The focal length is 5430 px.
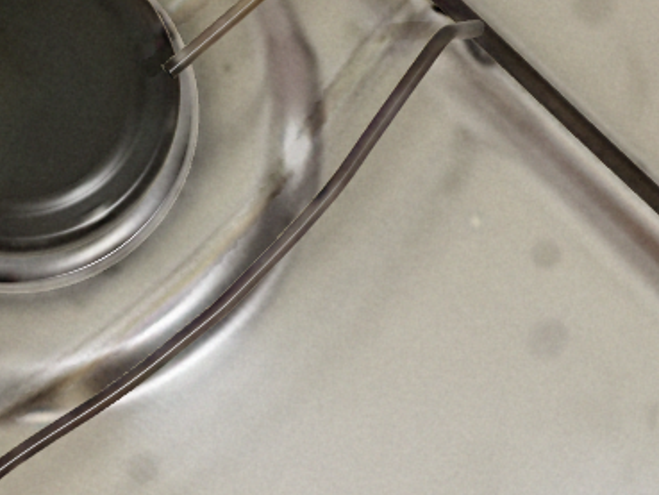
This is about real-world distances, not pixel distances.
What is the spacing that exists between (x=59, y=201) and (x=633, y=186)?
0.126 metres

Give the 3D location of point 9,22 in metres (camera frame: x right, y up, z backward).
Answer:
(-0.069, 0.049, -1.174)

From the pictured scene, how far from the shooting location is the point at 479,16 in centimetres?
119.3

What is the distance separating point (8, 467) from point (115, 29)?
4.04 inches

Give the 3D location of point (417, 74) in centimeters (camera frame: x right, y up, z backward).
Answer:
(1.9, 3.7, -115.9)

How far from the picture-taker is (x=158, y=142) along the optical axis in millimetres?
1170

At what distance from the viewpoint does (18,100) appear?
3.838ft

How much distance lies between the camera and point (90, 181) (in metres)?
1.167

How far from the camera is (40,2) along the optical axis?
1.175m

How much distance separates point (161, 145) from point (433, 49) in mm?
62

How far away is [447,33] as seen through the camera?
116.4cm

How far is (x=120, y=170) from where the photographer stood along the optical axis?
1.168 metres

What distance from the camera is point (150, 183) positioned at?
3.839ft

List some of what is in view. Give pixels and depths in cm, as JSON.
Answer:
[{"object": "black burner", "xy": [74, 97], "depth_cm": 117.1}]
